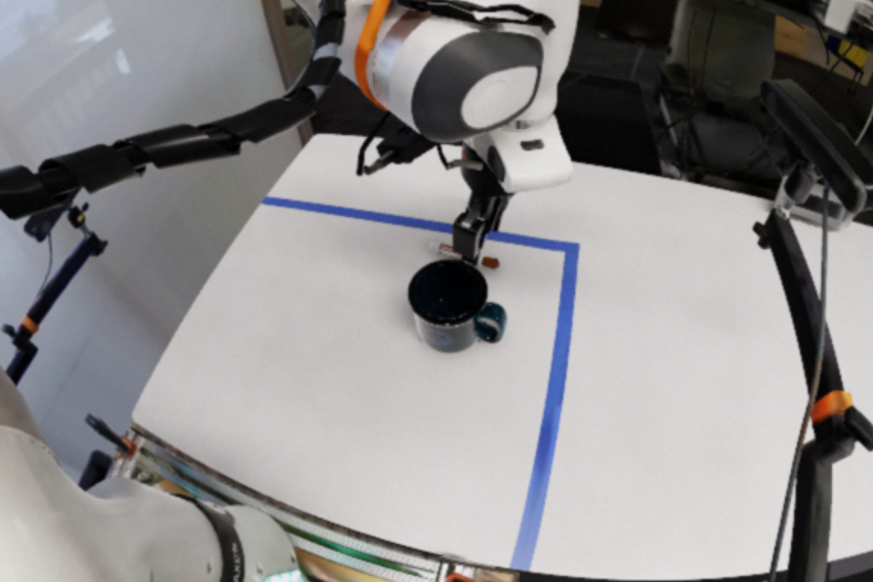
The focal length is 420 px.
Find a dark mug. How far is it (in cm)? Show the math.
Position in the image: (436, 304)
Endpoints: (442, 260), (470, 347)
Size in the image = sqrt((470 - 442)^2 + (347 - 260)^2) = 91 px
Real size ≈ 12.8 cm
Distance = focal length * real size / size in the image = 420 * 12.8 / 91 = 59.1 cm
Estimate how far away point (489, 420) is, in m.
0.504
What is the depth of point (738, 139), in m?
1.350
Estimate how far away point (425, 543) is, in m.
0.397
